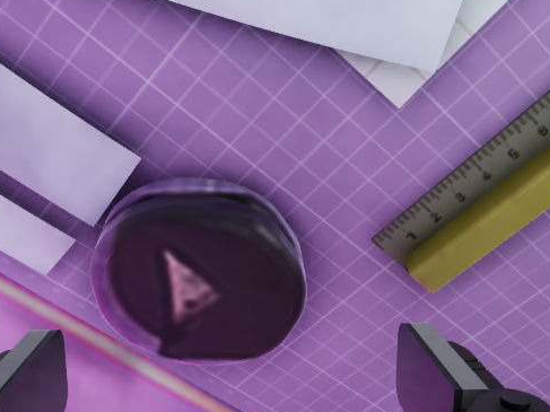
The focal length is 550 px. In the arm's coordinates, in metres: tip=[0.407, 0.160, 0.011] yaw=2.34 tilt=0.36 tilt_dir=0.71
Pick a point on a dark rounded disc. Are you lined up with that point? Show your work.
Dark rounded disc: at (232, 265)
Going straight down, the gripper lands at: (235, 289)
Error right in the picture ~ 0.000 m
Error up in the picture ~ 0.008 m
Picture right, in the arm's axes = (cos(yaw), sin(yaw)) = (cos(2.34), sin(2.34)) = (-0.696, 0.718)
Picture up, in the arm's axes = (-sin(yaw), cos(yaw)) = (-0.718, -0.696)
Move = error right * picture right + error up * picture up = 0.000 * (-0.696, 0.718) + 0.008 * (-0.718, -0.696) = (-0.006, -0.006) m
New position = tip + move = (0.407, 0.160) + (-0.006, -0.006) = (0.401, 0.154) m
Distance to move = sqrt((-0.006)**2 + (-0.006)**2) = 0.008 m
Lined up (within 0.02 m)? 0.008 < 0.02, so yes
